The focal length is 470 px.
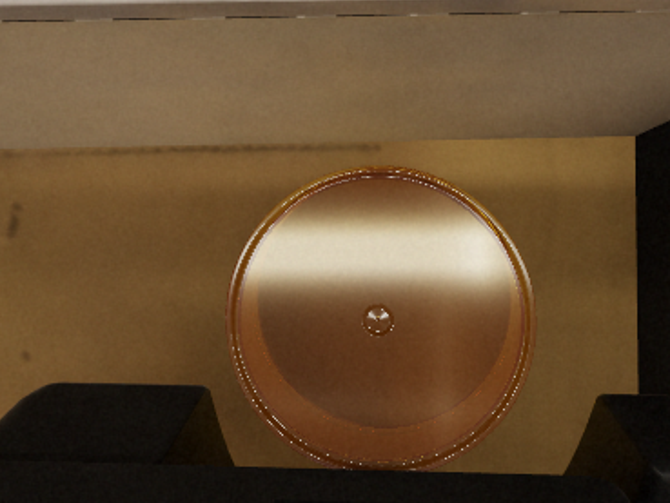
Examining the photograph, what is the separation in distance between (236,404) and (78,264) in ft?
0.26

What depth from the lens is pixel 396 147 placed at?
6.51 inches

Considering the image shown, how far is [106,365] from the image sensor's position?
0.18 meters

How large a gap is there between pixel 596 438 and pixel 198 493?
40mm

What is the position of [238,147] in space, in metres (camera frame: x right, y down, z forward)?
(-0.034, -0.038, 0.173)

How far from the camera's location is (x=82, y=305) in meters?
0.18

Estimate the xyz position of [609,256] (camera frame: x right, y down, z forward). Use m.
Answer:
(0.095, 0.002, 0.157)

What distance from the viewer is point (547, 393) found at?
161mm

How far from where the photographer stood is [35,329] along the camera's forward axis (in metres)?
0.18

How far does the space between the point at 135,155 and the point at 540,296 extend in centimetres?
15.4

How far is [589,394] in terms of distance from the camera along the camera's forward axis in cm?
15.9

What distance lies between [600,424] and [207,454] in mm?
42

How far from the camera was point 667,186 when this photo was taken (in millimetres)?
138

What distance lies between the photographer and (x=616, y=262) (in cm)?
15.7

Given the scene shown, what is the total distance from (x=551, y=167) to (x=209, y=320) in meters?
0.13

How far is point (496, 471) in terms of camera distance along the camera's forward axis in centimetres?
16.4

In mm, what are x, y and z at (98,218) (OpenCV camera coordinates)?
(-86, -13, 180)

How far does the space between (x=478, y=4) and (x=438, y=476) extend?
0.227 ft
